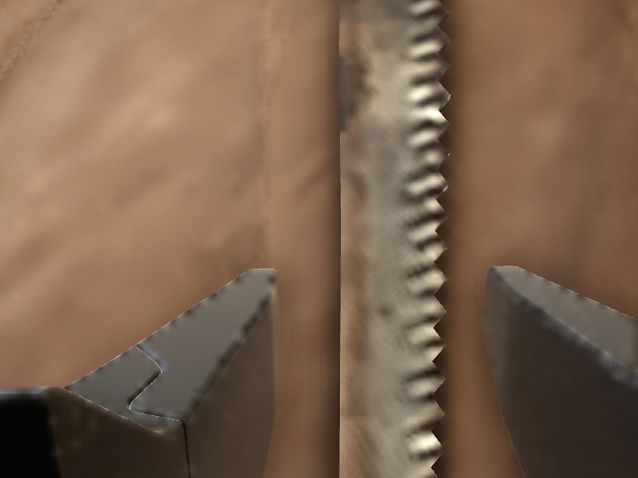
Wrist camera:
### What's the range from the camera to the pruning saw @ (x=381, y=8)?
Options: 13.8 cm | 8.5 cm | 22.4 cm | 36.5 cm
13.8 cm

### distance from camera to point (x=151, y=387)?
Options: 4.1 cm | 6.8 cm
6.8 cm

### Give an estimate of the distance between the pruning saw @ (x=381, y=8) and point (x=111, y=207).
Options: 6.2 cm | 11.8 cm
6.2 cm

